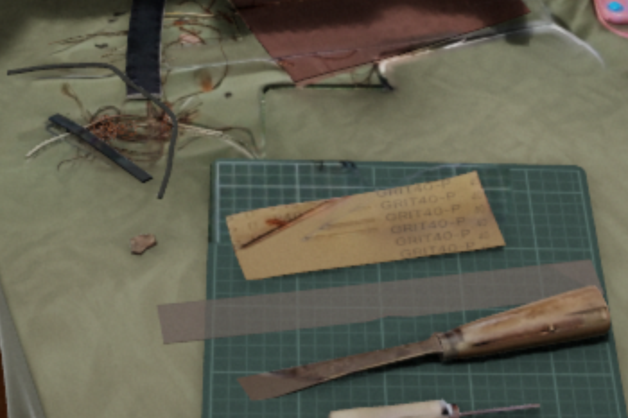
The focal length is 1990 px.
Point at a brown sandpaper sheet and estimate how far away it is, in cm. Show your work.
Pixel: (456, 225)
Endpoints: (235, 252), (491, 208)
Size in the image = sqrt((491 - 235)^2 + (252 - 208)^2) = 260 px
Actual size ≈ 20.2 cm
Depth = focal length * actual size / size in the image = 1990 * 20.2 / 260 = 154.6 cm
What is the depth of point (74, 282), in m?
1.466
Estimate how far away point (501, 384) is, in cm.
142.2
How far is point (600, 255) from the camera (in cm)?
153.8
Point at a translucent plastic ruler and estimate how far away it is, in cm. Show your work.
Pixel: (311, 314)
Endpoints: (159, 324), (598, 278)
Size in the image = sqrt((598 - 159)^2 + (324 - 278)^2) = 441 px
Actual size ≈ 33.0 cm
Depth = focal length * actual size / size in the image = 1990 * 33.0 / 441 = 148.9 cm
